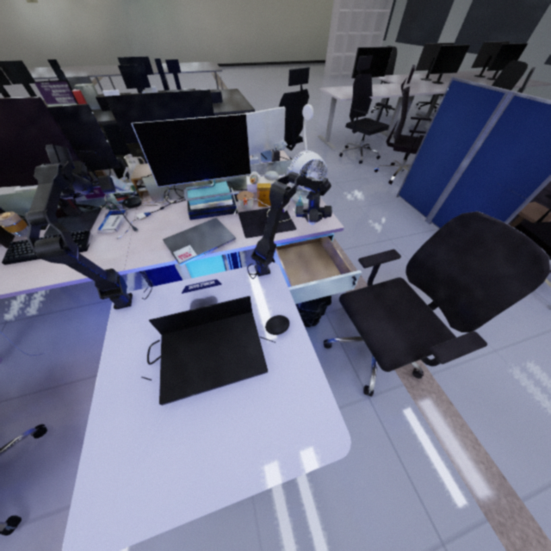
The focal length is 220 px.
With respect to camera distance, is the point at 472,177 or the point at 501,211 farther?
the point at 472,177

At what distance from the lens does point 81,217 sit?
51.42 inches

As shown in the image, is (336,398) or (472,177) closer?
(336,398)

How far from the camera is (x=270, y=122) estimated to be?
1461 mm

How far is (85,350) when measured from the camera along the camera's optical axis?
5.138ft

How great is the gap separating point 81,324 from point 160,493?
165.2cm

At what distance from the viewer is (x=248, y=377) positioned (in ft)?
2.425

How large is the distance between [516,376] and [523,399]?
0.140 metres

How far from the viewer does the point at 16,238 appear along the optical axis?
120.0cm

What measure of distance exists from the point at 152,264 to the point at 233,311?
53.5 cm

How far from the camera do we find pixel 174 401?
0.703 m

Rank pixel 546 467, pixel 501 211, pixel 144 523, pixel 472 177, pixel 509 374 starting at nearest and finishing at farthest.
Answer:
pixel 144 523
pixel 546 467
pixel 509 374
pixel 501 211
pixel 472 177

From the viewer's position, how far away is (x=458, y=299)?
110.9 cm

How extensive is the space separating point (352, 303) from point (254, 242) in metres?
0.668

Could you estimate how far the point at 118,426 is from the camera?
664 mm

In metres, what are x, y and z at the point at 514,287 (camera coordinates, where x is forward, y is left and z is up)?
(0.901, -0.975, -0.047)

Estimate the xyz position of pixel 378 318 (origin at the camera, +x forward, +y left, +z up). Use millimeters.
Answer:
(1232, -574, -238)
